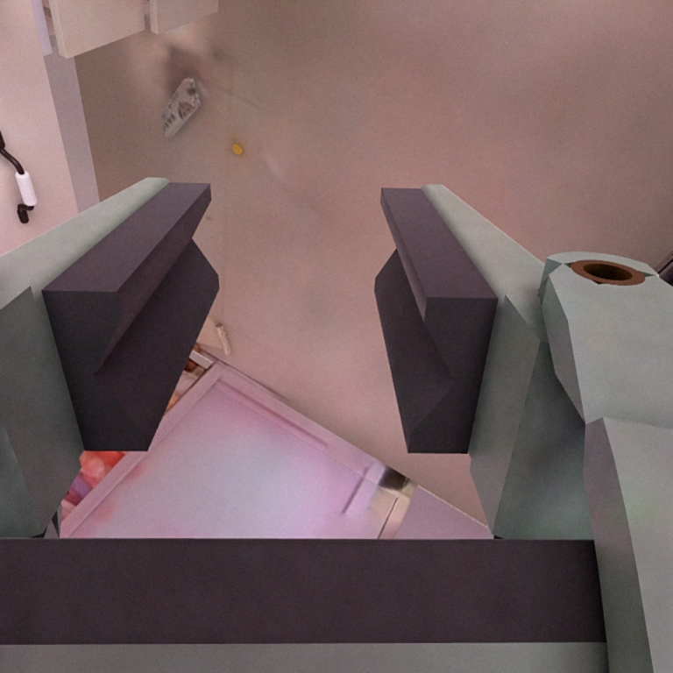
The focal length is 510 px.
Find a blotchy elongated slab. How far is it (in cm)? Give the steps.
Position in the image: (172, 124)
Opposite edges: (170, 101), (191, 114)
Span in the image = √((191 - 170)² + (114 - 101)²) = 25 px
Physical span ≈ 5.4 cm
Depth = focal length × physical span / span in the image = 510 × 5.4 / 25 = 110.2 cm
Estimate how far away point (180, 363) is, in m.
0.077
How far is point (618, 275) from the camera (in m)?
0.046
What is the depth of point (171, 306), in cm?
8.1
